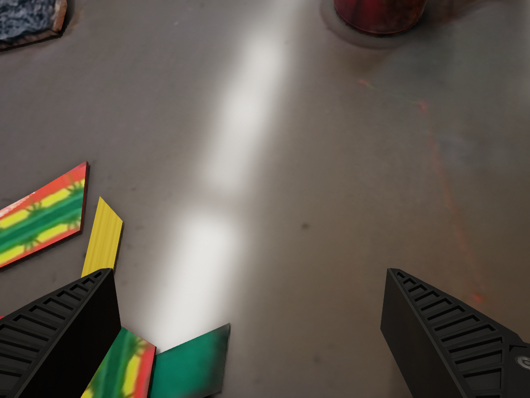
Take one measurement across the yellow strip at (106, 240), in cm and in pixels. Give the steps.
True size ≈ 2.2 cm
Endpoints: (90, 237), (118, 243)
Apparent size = √((118 − 90)² + (243 − 237)²) = 29 px
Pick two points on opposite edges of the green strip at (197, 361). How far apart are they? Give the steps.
True size ≈ 4.6 cm
Endpoints: (155, 355), (224, 365)
Apparent size = √((224 − 155)² + (365 − 355)²) = 70 px
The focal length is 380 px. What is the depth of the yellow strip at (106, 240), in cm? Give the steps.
Distance from the camera = focal length × true size ÷ apparent size = 380 × 2.2 ÷ 29 = 28.8 cm
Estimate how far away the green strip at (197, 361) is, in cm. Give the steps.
Distance from the camera = focal length × true size ÷ apparent size = 380 × 4.6 ÷ 70 = 25.0 cm
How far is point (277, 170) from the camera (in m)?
0.32
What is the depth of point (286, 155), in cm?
32.1
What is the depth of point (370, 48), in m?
0.37
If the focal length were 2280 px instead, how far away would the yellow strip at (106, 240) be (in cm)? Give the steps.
Distance from the camera = focal length × true size ÷ apparent size = 2280 × 2.2 ÷ 29 = 173.0 cm
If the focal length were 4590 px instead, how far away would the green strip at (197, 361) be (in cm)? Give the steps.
Distance from the camera = focal length × true size ÷ apparent size = 4590 × 4.6 ÷ 70 = 301.6 cm
